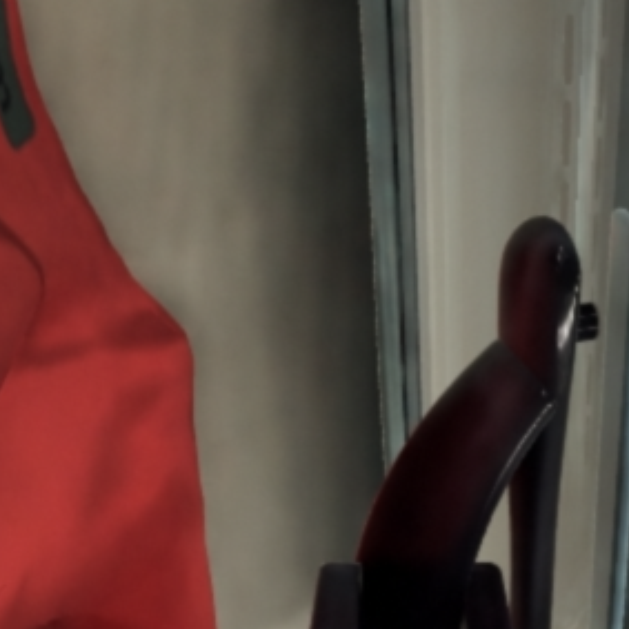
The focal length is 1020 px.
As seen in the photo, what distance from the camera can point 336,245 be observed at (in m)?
0.336

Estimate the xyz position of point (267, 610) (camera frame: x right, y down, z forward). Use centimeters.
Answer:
(-1.6, 9.9, 33.6)

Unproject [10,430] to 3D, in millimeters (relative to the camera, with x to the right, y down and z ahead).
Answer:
(-67, 26, 231)

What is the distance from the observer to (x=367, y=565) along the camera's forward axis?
160mm

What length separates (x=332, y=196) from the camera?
13.02 inches

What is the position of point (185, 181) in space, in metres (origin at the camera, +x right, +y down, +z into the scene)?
(-0.033, -0.034, 0.278)

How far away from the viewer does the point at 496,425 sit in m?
0.144

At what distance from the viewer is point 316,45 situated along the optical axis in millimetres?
313

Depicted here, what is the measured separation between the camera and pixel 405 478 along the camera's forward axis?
15.4 centimetres

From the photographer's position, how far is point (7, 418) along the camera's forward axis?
23.1cm

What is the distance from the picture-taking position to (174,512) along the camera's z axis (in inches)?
10.03

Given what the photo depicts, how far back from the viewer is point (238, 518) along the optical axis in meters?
0.316
